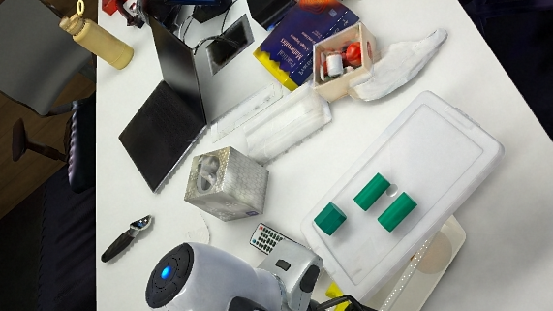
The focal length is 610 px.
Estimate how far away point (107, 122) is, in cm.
201.3
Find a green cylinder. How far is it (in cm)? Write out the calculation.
Position in the image: (371, 196)
Edges: (359, 205), (384, 178)
Span in pixels = √((384 - 359)² + (205 - 178)²) = 37 px
Real span ≈ 6.0 cm
Distance from the camera = focal length · real span / span in pixels = 610 · 6.0 / 37 = 98.9 cm
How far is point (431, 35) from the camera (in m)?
1.263
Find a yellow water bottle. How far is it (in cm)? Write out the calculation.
Position in the image: (90, 40)
Edges: (72, 15), (126, 65)
Span in pixels = √((126 - 72)² + (65 - 15)²) = 74 px
Real span ≈ 24.8 cm
Distance from the camera = focal length · real span / span in pixels = 610 · 24.8 / 74 = 204.4 cm
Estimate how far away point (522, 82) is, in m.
1.964
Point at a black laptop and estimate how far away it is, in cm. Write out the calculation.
Position in the image: (143, 141)
Edges: (149, 187), (184, 42)
Span in pixels = √((184 - 149)² + (187 - 42)²) = 149 px
Real span ≈ 40.7 cm
Distance from the camera = focal length · real span / span in pixels = 610 · 40.7 / 149 = 166.6 cm
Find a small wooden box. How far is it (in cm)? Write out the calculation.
Position in the image: (361, 72)
Edges: (313, 77), (376, 47)
Span in pixels = √((376 - 313)² + (77 - 47)²) = 70 px
Real span ≈ 15.6 cm
Distance from the camera = focal length · real span / span in pixels = 610 · 15.6 / 70 = 135.9 cm
